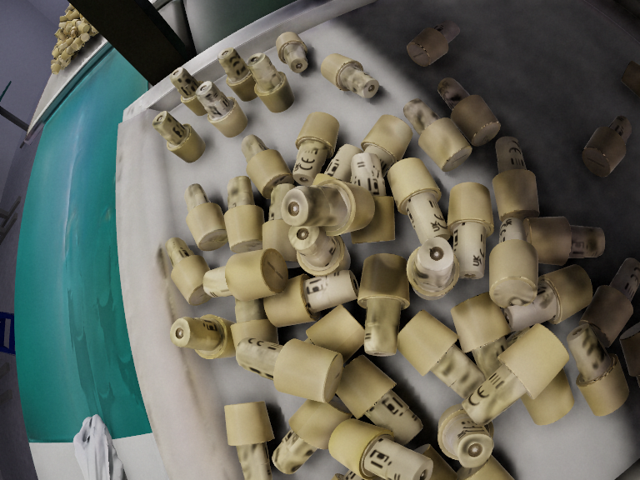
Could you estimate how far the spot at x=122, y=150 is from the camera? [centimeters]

20 centimeters.

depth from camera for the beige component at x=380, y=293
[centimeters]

12 centimeters.

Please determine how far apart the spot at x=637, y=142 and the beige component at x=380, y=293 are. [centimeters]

19 centimeters.

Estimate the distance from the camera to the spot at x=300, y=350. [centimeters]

11 centimeters.

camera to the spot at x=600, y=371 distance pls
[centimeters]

8 centimeters.

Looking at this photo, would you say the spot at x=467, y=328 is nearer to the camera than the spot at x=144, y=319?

Yes.

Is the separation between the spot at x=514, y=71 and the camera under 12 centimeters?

No.

